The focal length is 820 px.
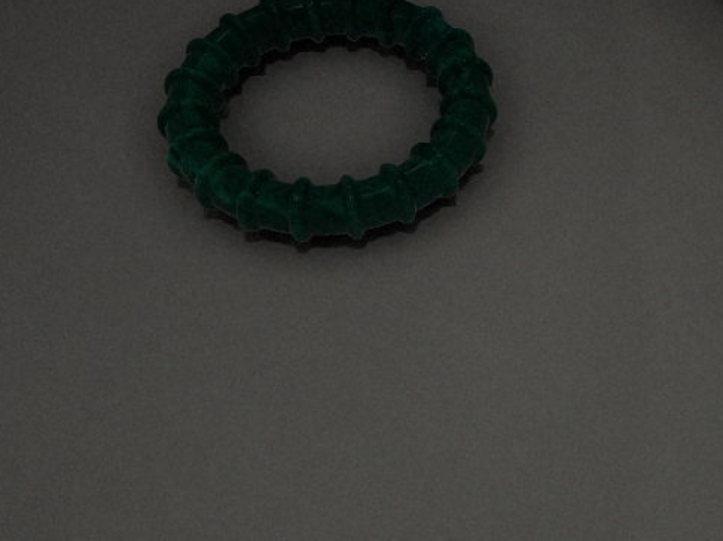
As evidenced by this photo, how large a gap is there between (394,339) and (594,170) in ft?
0.17

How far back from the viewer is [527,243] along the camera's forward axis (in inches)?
5.75

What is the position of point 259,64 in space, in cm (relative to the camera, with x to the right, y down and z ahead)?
(-2.0, -4.4, 17.9)

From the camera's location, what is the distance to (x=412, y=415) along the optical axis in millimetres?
130

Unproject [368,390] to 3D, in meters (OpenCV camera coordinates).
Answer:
(0.002, 0.019, 0.133)

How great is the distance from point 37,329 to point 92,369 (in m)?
0.01

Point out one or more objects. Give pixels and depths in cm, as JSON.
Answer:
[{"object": "green ring", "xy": [201, 107], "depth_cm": 15.7}]

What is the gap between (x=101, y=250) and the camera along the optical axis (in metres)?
0.15

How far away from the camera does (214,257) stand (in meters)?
0.15

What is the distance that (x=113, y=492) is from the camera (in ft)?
0.42

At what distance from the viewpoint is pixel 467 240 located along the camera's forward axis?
0.484 ft

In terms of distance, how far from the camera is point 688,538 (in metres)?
0.11

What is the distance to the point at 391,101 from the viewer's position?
16.9cm

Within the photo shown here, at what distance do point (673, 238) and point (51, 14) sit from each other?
14.3 centimetres

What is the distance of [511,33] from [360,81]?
0.04m
